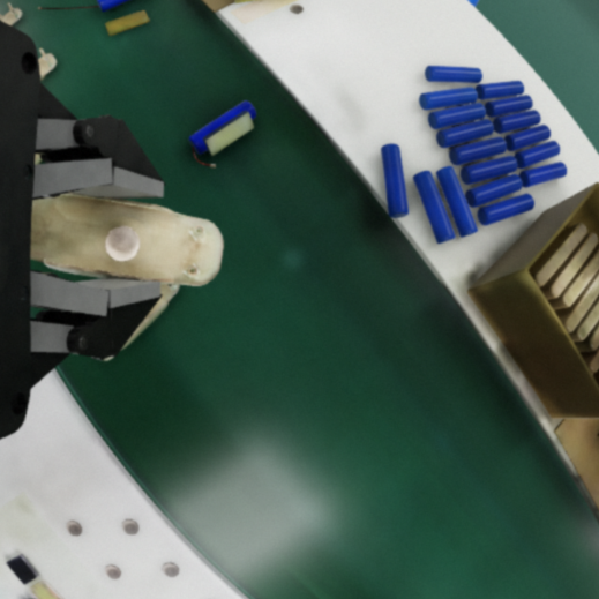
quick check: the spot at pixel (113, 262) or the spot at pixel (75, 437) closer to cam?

The spot at pixel (113, 262)

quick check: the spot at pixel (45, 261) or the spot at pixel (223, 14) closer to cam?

The spot at pixel (45, 261)

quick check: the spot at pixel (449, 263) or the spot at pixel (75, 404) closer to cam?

The spot at pixel (75, 404)

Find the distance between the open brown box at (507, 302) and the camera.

Approximately 0.332 m

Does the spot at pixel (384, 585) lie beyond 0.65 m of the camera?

No

